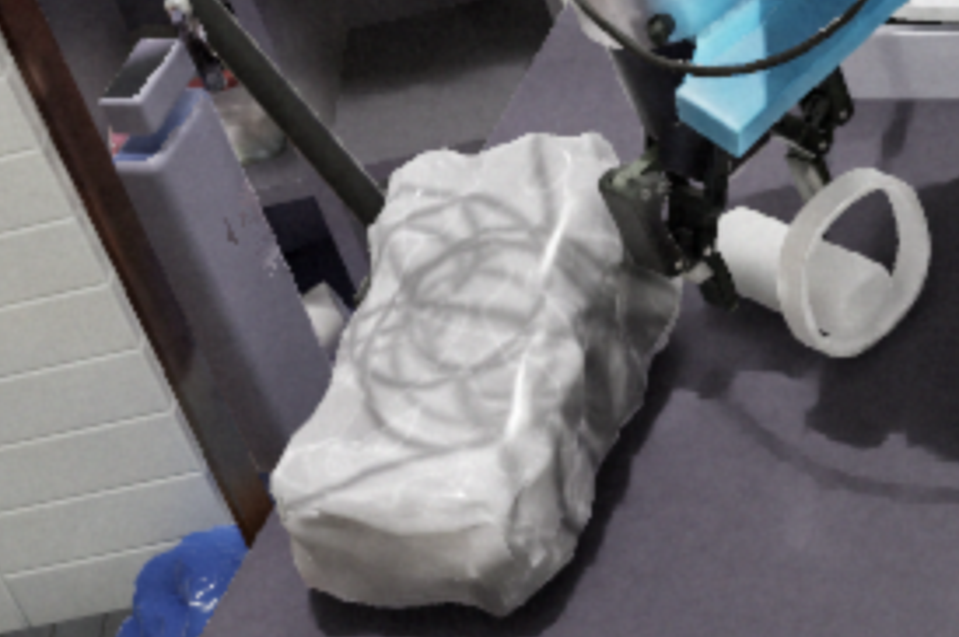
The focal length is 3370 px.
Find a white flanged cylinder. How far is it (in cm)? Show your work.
Location: (778, 271)
Edges: (749, 297), (927, 238)
Size in the image = sqrt((927 - 749)**2 + (297 - 238)**2) = 188 px
Physical size ~ 9.7 cm
Distance from the camera = focal length * physical size / size in the image = 3370 * 9.7 / 188 = 173.9 cm
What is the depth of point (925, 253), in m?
1.69
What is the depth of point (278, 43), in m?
2.74
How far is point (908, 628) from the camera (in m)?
1.53
